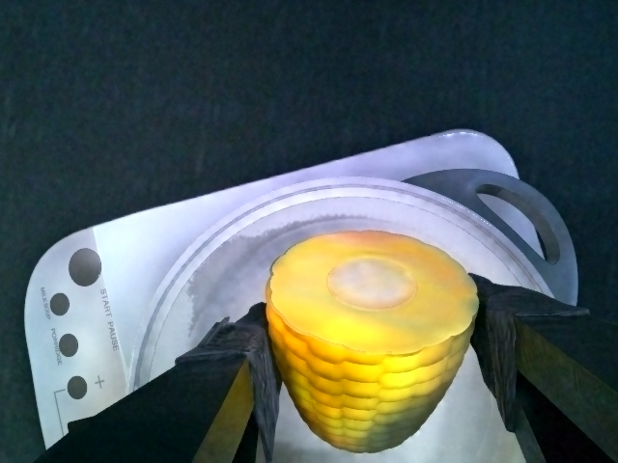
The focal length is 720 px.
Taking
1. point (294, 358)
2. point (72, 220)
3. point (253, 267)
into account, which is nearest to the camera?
point (294, 358)

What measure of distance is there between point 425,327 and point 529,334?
0.059 ft

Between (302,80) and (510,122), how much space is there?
83 millimetres

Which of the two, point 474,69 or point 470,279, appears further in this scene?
point 474,69

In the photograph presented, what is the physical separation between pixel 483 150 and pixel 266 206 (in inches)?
3.64

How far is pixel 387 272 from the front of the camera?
13.4 cm

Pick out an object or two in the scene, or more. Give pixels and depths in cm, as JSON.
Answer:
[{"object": "yellow toy food", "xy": [368, 317], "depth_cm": 12.3}]

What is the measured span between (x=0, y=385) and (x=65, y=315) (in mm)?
51

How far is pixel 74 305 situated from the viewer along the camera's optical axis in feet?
0.817

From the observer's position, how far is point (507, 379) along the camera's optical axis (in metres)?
0.122

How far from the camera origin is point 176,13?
292mm

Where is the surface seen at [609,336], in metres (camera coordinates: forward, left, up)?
(0.101, -0.043, -0.015)

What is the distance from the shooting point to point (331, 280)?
5.16 inches

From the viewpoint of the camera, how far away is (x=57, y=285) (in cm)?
25.2

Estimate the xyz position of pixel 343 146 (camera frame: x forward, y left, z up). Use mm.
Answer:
(282, -13, 34)

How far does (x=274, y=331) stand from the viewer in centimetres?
12.8

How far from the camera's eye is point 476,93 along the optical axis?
28.2 centimetres

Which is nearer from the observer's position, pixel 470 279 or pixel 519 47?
pixel 470 279
